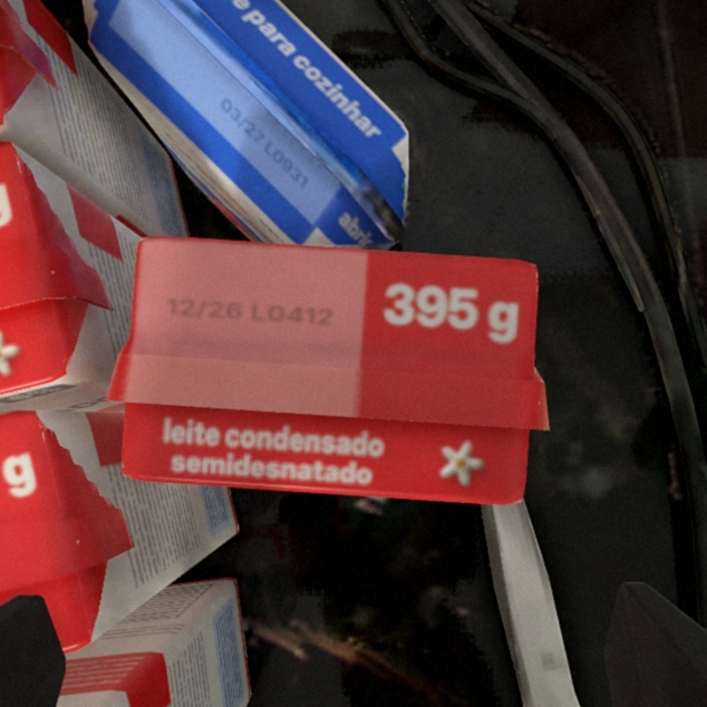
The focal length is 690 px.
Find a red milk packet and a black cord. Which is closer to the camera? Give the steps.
Red milk packet: pixel (244, 337), depth ≈ 11.2 cm
Black cord: pixel (578, 73), depth ≈ 22.2 cm
Depths: 11.2 < 22.2
Closer: red milk packet
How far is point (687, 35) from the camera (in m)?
0.23
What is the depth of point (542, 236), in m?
0.23
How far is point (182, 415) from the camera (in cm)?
11.1
